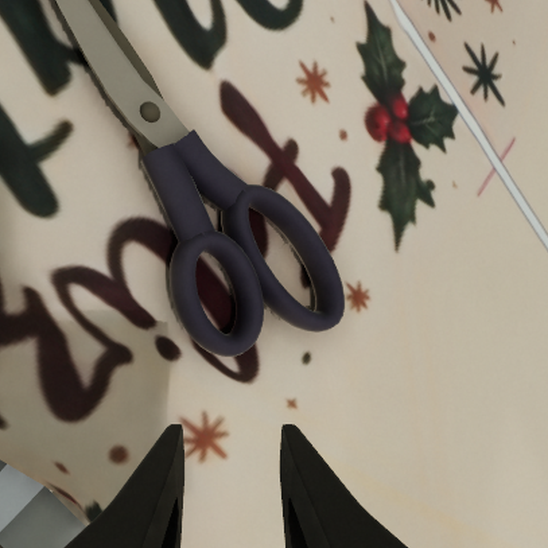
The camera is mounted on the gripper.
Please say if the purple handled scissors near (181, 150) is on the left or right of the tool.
left
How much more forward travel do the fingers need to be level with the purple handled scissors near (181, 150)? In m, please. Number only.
0.101
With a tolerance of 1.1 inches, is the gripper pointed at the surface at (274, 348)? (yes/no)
No
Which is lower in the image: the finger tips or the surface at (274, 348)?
The finger tips
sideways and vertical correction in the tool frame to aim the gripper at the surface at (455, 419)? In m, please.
right by 0.125 / down by 0.099
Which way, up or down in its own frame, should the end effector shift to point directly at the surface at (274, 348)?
down
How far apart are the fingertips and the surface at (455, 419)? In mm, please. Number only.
198
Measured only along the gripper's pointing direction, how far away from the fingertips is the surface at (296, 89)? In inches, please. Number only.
6.2
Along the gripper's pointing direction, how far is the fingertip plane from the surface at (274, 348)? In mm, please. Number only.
94
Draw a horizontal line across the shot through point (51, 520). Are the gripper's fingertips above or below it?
Above
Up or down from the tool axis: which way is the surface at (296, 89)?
up
